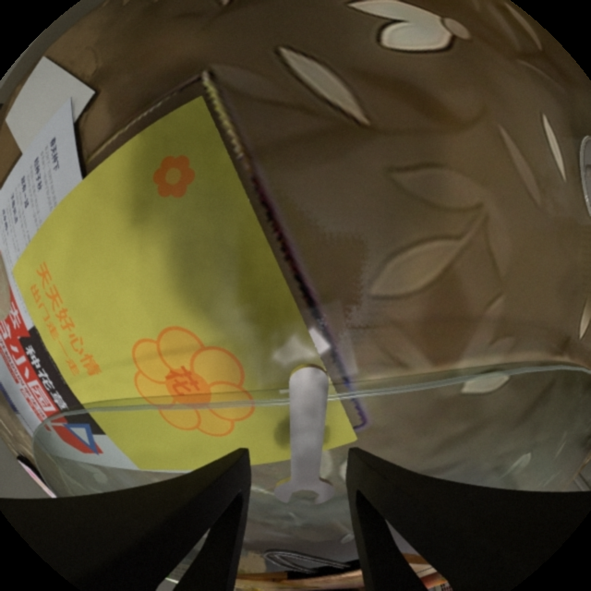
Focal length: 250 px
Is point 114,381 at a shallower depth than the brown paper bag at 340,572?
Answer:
Yes
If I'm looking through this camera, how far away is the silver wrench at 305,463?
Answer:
7.5 centimetres.
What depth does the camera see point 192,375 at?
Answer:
Depth: 9.5 centimetres.
